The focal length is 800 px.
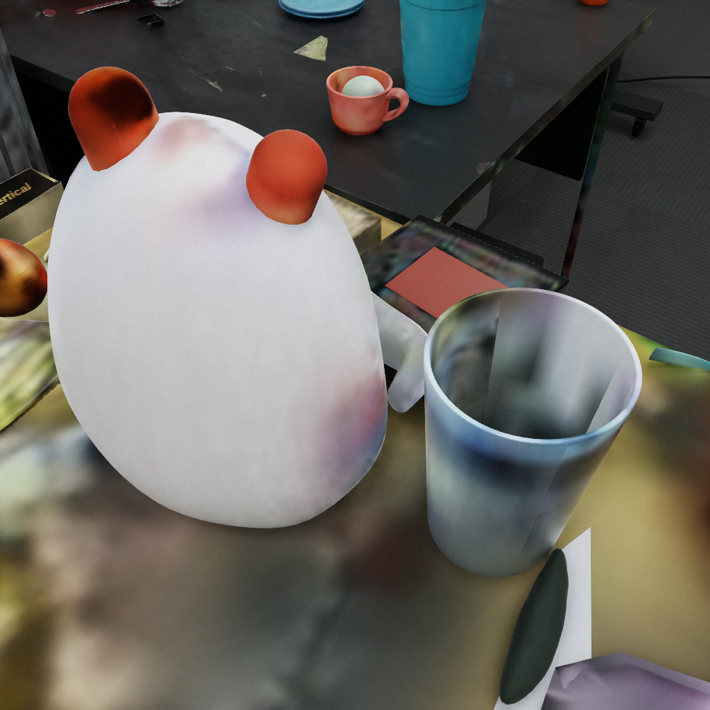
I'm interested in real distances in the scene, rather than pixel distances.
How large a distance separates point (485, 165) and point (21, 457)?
447mm

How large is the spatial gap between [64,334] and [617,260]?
5.263ft

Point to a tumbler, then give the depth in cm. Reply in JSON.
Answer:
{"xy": [532, 383], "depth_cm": 38.8}

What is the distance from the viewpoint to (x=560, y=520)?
0.357 metres

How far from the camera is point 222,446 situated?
0.329 m

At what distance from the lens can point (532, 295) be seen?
354 millimetres

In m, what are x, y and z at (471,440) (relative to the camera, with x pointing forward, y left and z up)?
(0.308, -0.045, -0.033)

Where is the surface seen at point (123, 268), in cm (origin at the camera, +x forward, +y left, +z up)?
(30.1, 8.8, 3.3)

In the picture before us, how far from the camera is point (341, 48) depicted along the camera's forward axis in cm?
84.9

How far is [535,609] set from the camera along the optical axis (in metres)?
0.363

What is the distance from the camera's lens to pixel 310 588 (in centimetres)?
39.2

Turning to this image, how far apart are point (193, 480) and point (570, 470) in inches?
6.30

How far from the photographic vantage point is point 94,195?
30.6cm

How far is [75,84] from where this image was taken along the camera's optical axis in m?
0.296

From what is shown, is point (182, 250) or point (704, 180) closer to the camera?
point (182, 250)

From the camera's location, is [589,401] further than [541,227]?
No

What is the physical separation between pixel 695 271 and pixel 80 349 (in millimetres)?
1659

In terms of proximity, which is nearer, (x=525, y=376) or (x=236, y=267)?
(x=236, y=267)

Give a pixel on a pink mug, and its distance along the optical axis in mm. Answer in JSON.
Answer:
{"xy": [352, 107], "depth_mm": 699}
